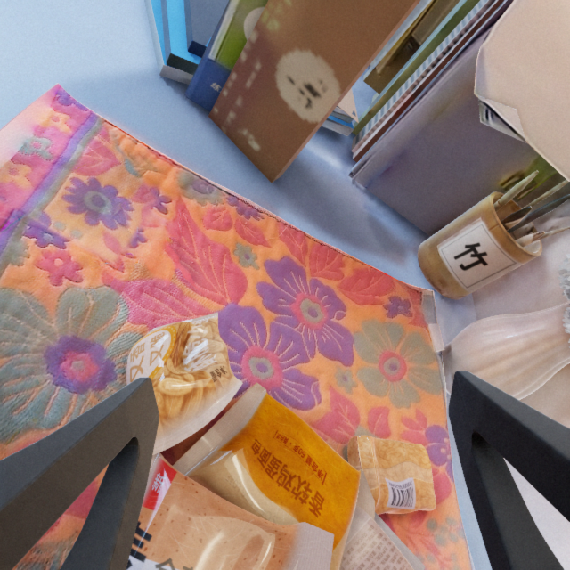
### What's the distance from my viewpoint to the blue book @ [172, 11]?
roughly 54.7 centimeters

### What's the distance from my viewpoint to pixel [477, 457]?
roughly 9.9 centimeters

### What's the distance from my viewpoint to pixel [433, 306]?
roughly 55.9 centimeters

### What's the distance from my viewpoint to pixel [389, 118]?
roughly 60.7 centimeters

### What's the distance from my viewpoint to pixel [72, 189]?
roughly 37.9 centimeters

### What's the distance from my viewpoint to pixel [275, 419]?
roughly 34.8 centimeters

